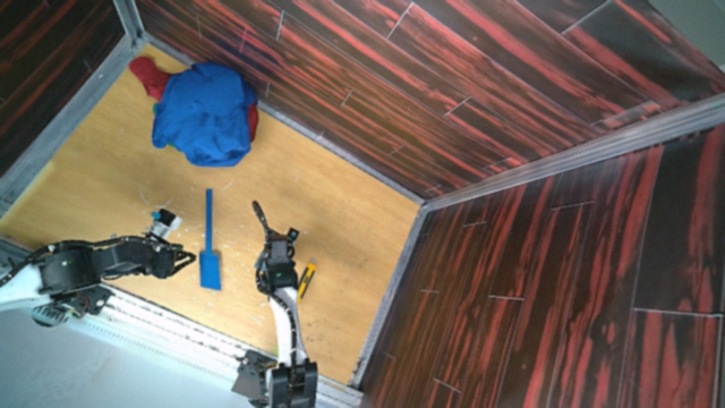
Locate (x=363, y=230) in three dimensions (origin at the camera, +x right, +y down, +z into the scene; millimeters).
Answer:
(2, 97, 1284)

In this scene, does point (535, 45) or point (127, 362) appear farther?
point (127, 362)

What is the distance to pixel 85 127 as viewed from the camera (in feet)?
3.389

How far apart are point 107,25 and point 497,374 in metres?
1.403

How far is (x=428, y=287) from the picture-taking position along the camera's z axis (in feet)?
3.673

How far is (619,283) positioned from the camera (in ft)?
1.915

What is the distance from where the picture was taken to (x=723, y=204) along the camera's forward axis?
51.0cm

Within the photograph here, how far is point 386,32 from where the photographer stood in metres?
0.724

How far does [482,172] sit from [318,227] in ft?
1.867

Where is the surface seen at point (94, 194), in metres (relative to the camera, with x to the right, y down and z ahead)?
(-0.771, -0.028, 1.011)

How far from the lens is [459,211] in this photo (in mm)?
1214

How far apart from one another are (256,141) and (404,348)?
83.1cm

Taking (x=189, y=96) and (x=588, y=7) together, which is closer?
(x=588, y=7)

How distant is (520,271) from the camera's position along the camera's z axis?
80.3 cm

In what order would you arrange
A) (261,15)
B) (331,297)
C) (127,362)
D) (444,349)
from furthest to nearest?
(331,297), (127,362), (444,349), (261,15)

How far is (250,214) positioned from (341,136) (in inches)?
16.02

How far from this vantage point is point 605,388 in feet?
1.720
